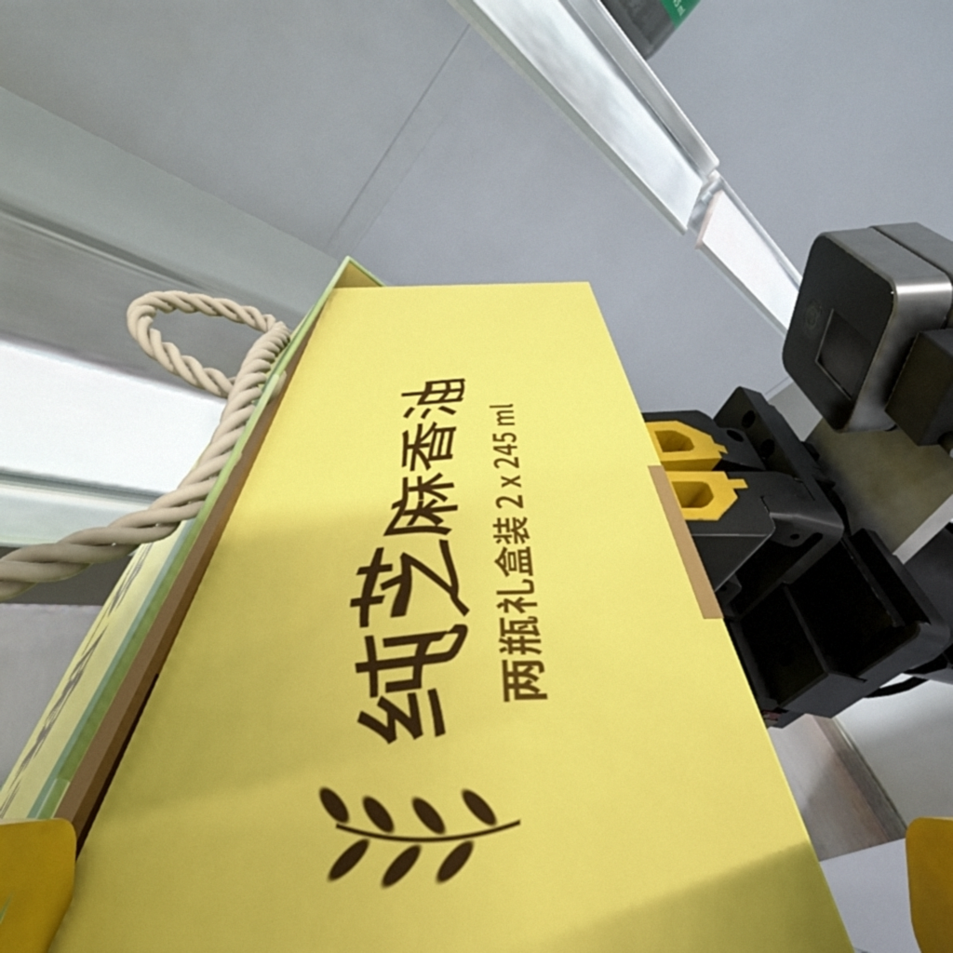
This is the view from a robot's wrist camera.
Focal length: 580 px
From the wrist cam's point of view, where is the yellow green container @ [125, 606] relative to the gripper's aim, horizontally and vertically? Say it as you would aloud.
eight centimetres left; two centimetres up
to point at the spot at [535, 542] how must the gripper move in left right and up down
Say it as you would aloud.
one centimetre right; four centimetres up
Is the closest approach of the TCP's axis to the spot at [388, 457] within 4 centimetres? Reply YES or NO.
NO
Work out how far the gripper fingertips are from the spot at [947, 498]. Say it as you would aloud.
fifteen centimetres
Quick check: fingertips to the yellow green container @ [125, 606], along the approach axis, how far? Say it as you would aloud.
seven centimetres
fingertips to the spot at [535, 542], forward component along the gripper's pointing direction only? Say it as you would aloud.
four centimetres
